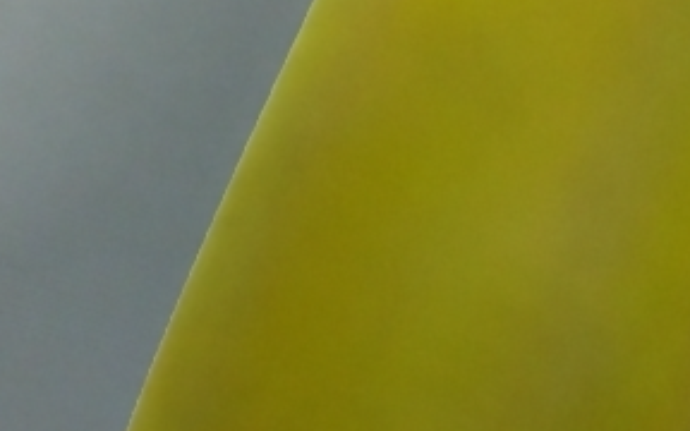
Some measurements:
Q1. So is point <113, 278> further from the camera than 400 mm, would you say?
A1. no

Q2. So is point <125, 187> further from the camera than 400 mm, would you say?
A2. no

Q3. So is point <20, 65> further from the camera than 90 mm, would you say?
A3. yes

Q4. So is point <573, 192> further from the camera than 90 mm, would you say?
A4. no

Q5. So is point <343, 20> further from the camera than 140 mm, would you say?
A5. no

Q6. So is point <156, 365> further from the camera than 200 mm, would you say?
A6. no

